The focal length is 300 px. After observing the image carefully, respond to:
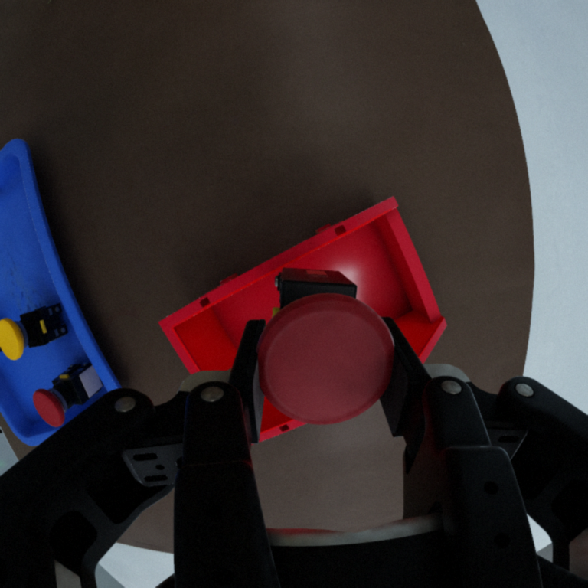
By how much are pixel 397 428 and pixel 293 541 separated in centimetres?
4.8

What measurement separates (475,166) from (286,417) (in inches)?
10.92

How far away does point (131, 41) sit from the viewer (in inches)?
7.89

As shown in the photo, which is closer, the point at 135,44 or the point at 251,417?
the point at 251,417

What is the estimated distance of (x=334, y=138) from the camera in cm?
22.9

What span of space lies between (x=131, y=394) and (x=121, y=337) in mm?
250

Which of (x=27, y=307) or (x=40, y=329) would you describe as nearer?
(x=40, y=329)

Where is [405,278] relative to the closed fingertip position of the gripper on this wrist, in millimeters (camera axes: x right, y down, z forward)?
(82, -30, 126)

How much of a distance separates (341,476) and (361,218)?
0.287m

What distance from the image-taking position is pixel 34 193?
19.8 centimetres

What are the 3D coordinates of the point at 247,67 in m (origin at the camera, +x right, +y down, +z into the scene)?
(-0.042, -0.206, 0.214)

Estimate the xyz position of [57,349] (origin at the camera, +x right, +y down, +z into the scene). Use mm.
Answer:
(-270, 63, 261)

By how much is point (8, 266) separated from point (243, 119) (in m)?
0.326

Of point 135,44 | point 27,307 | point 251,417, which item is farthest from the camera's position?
point 27,307

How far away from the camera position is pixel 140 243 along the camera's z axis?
245mm

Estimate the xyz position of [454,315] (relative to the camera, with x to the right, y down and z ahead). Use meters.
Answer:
(0.156, 0.021, 0.260)

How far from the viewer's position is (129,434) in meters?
0.047

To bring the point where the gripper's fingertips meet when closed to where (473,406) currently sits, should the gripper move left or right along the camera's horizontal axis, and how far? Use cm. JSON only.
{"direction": "right", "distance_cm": 2.8}

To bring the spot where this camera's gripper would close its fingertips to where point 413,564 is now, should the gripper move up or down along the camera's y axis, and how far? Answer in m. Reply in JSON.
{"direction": "down", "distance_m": 0.019}

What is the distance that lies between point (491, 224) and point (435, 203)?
0.217 ft

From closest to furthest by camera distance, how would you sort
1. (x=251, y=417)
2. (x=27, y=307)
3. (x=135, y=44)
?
(x=251, y=417), (x=135, y=44), (x=27, y=307)

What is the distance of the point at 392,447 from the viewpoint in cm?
28.8

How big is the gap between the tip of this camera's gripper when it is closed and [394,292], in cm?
16.4

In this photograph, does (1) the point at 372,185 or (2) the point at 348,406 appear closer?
(2) the point at 348,406

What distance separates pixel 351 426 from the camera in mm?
282

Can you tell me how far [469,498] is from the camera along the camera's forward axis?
29 millimetres

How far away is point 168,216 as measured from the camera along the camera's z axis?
240mm
